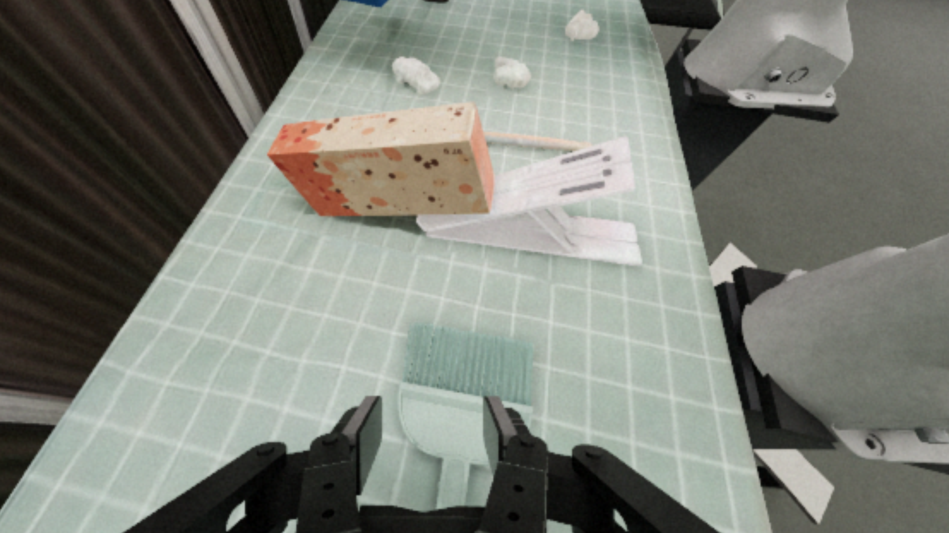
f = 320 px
how far left-right is the surface at (747, 395) relative to the hand
Answer: 297 mm to the right.
My fingers vs the speckled box at (333, 173): how far apart, left to right?
Answer: It's 105 mm to the left.
Is the wooden stick at (559, 144) inside 220 mm of the manipulator's finger tips? Answer yes or no.
Answer: no
how far till the fingertips are even with the speckled box at (333, 173)
Answer: That'd be 180 mm.
How should the jaws travel relative to themselves to get to the surface at (473, 424)?
Answer: Go 32 mm to the right, 67 mm down and 135 mm forward.
Depth to the surface at (747, 395), please.
Answer: Estimated at 303 mm.
Looking at the wrist camera feed, what's the up/down separation between the speckled box at (333, 173) and the gripper's pointing line?
Answer: I'd say 165 mm up.
